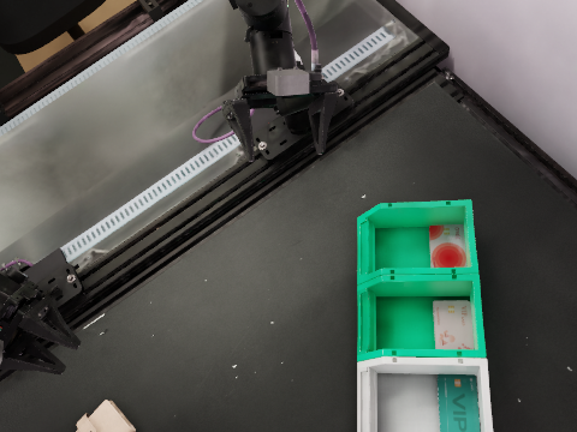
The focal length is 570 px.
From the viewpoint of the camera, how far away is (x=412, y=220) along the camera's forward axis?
938 millimetres

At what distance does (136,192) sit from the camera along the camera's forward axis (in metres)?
1.112

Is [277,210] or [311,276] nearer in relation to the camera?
[311,276]

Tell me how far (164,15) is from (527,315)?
996mm

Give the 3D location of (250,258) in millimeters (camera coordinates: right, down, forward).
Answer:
(-67, 76, 1004)

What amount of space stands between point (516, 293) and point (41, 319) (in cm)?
69.1

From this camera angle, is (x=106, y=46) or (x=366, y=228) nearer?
(x=366, y=228)

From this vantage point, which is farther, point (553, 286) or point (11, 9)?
point (11, 9)

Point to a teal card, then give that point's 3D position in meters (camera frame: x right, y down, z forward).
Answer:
[451,394], at (0.237, 0.260, 0.834)

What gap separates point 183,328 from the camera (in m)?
0.977

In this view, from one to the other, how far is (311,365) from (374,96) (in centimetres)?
51.8

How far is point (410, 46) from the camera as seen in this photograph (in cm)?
111.9

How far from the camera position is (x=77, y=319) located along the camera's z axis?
41.20 inches

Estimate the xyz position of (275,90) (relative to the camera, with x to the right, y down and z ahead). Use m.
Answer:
(-0.014, -0.143, 0.647)

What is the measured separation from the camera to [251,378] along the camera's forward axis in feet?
3.005

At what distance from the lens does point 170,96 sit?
1.195 m

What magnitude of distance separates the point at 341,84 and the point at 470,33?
250 mm

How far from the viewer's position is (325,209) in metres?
1.014
